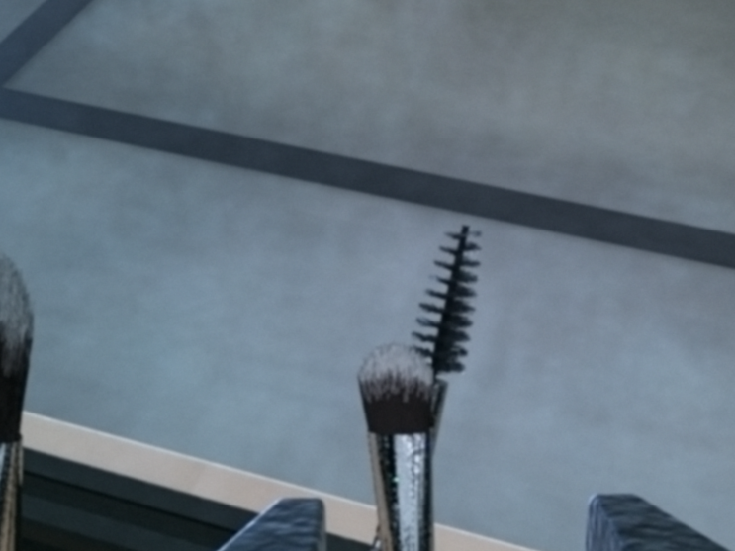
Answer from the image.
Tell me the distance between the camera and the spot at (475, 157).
163 cm
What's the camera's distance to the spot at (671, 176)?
158 cm
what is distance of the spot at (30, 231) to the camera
154 cm
